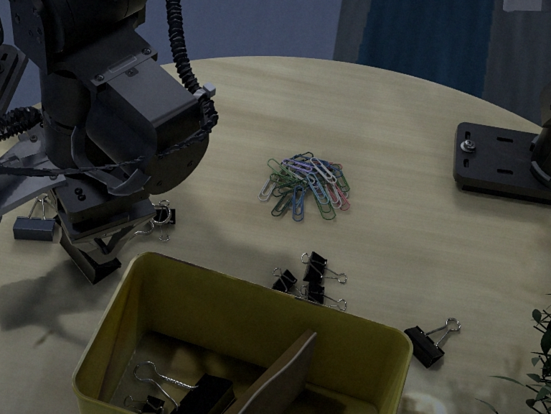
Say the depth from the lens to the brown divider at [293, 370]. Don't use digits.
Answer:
Twenty-nine inches.
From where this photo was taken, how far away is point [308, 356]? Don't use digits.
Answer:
Twenty-nine inches.
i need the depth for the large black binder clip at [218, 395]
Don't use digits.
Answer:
Thirty inches.
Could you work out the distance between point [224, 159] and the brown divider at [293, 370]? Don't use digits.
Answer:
Eleven inches.
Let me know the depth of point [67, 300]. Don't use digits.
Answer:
Thirty-three inches.
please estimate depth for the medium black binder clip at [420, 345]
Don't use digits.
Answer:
Thirty-two inches.
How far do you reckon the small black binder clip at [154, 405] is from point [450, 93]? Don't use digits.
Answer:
Eighteen inches.
